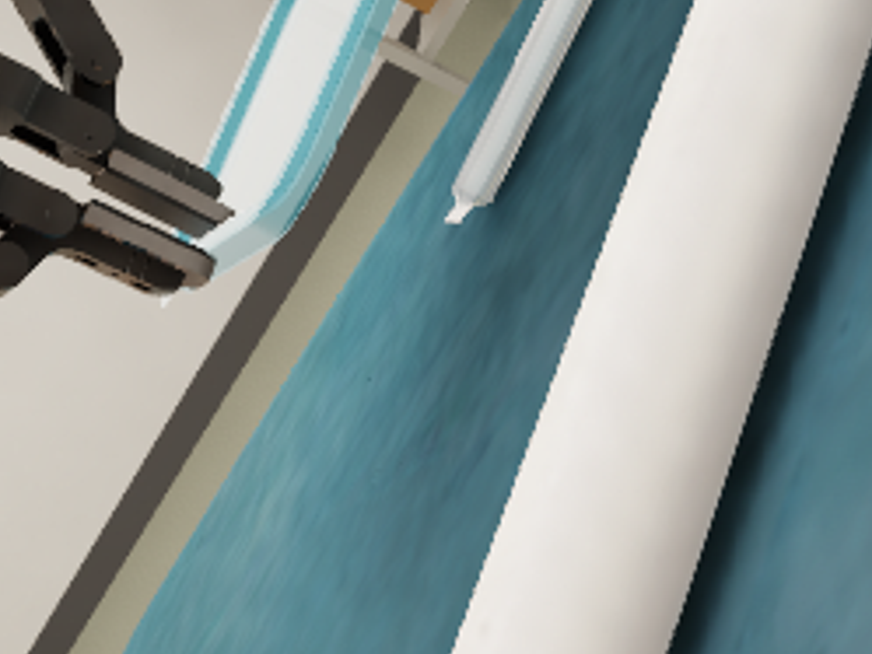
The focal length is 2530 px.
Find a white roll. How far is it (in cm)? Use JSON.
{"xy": [677, 316], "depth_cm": 48.5}
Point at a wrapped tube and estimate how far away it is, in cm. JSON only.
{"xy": [551, 26], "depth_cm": 77.8}
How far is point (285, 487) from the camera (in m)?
0.875
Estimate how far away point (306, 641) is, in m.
0.746
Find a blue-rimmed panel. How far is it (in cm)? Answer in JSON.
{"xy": [302, 131], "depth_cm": 59.9}
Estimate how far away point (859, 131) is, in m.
0.515
